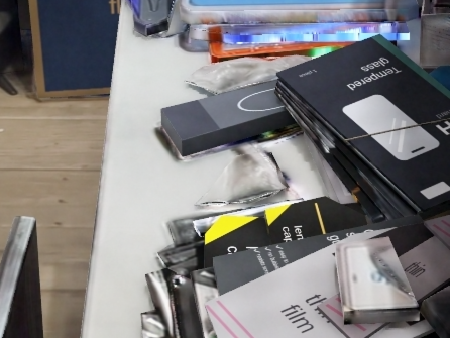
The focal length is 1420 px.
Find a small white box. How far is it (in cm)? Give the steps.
Pixel: (374, 293)
Edges: (339, 286), (406, 278)
Apparent size = √((406 − 339)² + (286 − 278)²) = 67 px
True size ≈ 4.3 cm
Depth = focal length × true size ÷ apparent size = 1420 × 4.3 ÷ 67 = 91.1 cm
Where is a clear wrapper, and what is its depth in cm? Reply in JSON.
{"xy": [246, 172], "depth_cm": 105.3}
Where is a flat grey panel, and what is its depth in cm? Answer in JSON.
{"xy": [8, 327], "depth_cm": 132.7}
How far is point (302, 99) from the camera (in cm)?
108.0
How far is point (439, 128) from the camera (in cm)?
103.9
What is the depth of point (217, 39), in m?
1.202
